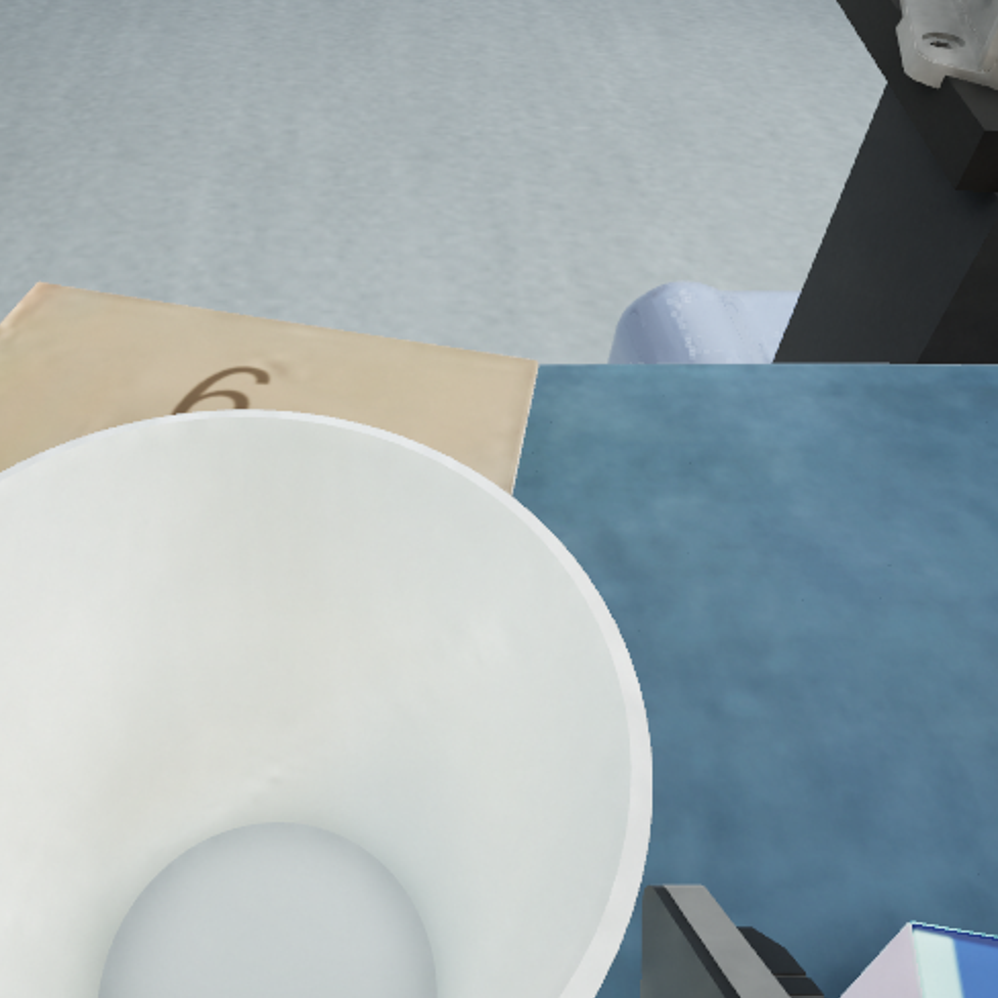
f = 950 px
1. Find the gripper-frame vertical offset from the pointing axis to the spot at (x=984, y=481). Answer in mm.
up 56 millimeters
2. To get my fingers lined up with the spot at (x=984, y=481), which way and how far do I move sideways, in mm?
right 178 millimeters
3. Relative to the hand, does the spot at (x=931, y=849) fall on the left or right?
right
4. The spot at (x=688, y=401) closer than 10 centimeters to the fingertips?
no
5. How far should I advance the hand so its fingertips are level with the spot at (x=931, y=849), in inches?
about 2.5 inches
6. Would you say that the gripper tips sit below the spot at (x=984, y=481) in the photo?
yes
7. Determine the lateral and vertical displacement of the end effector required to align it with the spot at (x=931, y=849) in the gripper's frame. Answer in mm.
right 122 millimeters, then down 16 millimeters
